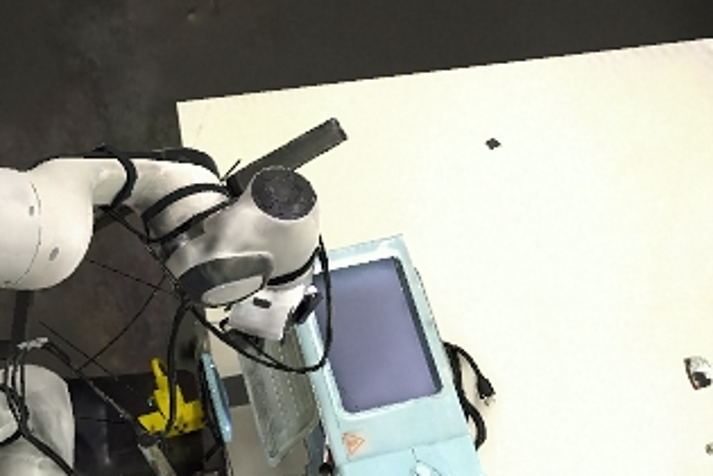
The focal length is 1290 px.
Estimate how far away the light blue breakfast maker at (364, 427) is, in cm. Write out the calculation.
Actual size ≈ 31.8 cm
Edge pixels: (231, 472), (456, 397)
Apparent size = √((456 - 231)² + (472 - 397)²) = 237 px
Depth = focal length × actual size / apparent size = 1290 × 31.8 / 237 = 173.1 cm
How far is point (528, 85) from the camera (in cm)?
213.0
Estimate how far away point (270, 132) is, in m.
2.094
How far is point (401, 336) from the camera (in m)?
1.727
